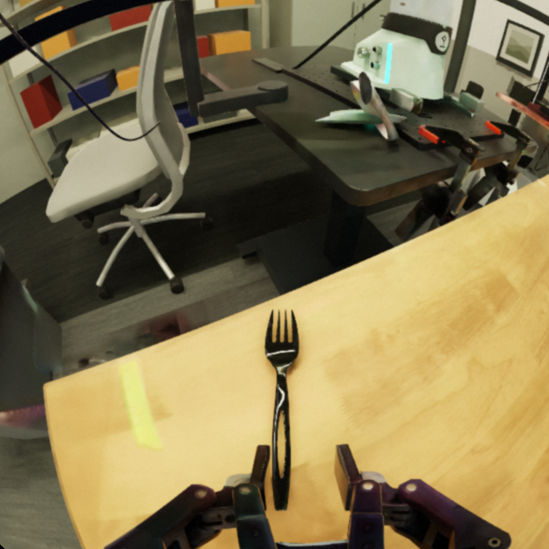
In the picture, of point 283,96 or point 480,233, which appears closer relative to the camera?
point 480,233

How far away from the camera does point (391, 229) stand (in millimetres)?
1330

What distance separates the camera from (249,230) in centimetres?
134.7

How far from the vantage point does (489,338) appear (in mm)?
229

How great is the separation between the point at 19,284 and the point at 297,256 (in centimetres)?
111.5

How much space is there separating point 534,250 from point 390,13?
1.476 ft

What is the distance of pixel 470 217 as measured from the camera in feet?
1.09

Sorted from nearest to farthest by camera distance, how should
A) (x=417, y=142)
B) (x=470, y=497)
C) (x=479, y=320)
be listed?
(x=470, y=497)
(x=479, y=320)
(x=417, y=142)

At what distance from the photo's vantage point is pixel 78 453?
0.18 meters

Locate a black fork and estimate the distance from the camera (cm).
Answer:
(277, 353), 22.3 cm

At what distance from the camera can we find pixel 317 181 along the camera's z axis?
5.146ft

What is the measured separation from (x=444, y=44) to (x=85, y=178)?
3.433 ft

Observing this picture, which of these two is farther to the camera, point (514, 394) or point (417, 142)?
point (417, 142)

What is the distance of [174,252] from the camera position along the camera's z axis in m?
1.28

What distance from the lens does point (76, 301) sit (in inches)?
44.59

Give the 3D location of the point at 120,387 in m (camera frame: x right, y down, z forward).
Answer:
(-0.143, 0.106, 0.219)

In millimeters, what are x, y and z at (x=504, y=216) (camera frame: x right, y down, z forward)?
(373, -91, 337)

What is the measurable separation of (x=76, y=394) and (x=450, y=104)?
2.457 ft
